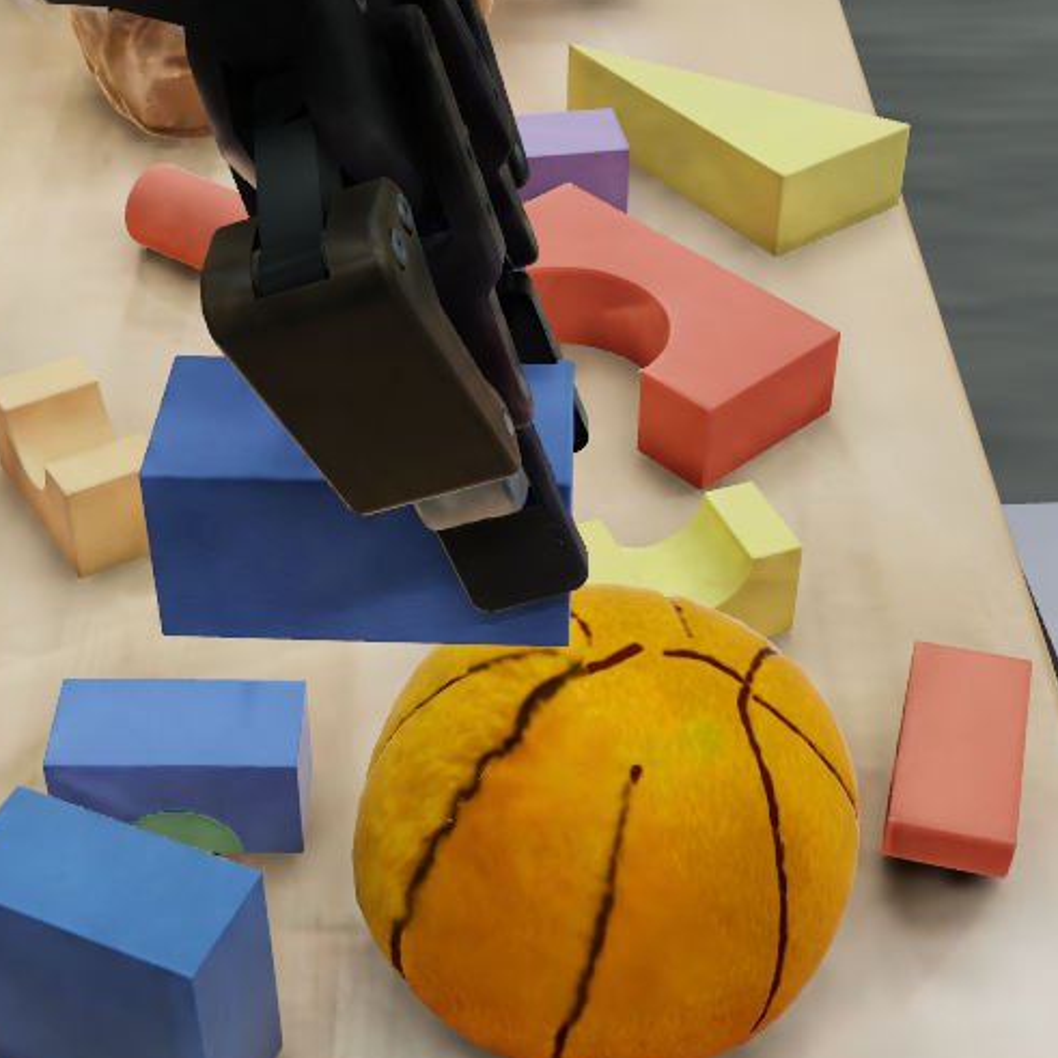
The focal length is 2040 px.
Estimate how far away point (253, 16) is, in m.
0.273
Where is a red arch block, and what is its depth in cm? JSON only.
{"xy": [606, 285], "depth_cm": 80.4}
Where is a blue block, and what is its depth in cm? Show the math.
Location: (199, 740)
Edge pixels: (43, 766), (312, 766)
Size in pixels = 312 - 43 = 269 px
Physical size ≈ 8.1 cm
Distance from the camera = focal length * physical size / size in pixels = 2040 * 8.1 / 269 = 61.4 cm
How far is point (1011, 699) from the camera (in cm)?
61.8
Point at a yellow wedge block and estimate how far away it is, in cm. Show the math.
Location: (701, 128)
Edge pixels: (711, 215), (743, 84)
Size in pixels = sqrt((743 - 711)^2 + (215 - 84)^2) = 135 px
Physical size ≈ 6.2 cm
Distance from the camera = focal length * physical size / size in pixels = 2040 * 6.2 / 135 = 93.7 cm
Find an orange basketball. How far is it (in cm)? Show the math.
Location: (660, 763)
Edge pixels: (366, 771), (850, 893)
Size in pixels = sqrt((850 - 366)^2 + (893 - 771)^2) = 499 px
Physical size ≈ 13.2 cm
Distance from the camera = focal length * physical size / size in pixels = 2040 * 13.2 / 499 = 54.0 cm
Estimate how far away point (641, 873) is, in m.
0.501
